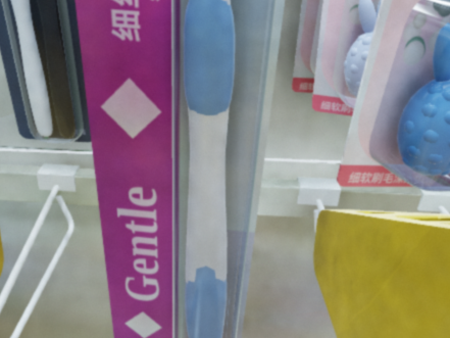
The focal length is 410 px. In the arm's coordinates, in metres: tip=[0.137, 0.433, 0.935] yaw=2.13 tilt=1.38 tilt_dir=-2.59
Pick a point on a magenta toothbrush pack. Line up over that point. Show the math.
Magenta toothbrush pack: pixel (182, 233)
Going straight down, the gripper lands: below the image
Offset right in the image ~ 0.006 m
Offset up in the image ~ 0.013 m
Image right, in the arm's axes = (cos(yaw), sin(yaw)) = (cos(2.13), sin(2.13)) = (-0.531, 0.848)
Image up, in the arm's axes = (-sin(yaw), cos(yaw)) = (-0.848, -0.531)
Move = offset right * image right + offset up * image up = 0.006 * (-0.531, 0.848) + 0.013 * (-0.848, -0.531) = (-0.014, -0.002) m
Target = tip + move = (0.137, 0.433) + (-0.014, -0.002) = (0.123, 0.431) m
Distance to move = sqrt((-0.014)**2 + (-0.002)**2) = 0.014 m
Already lined up (within 0.02 m)? 0.014 < 0.02, so yes
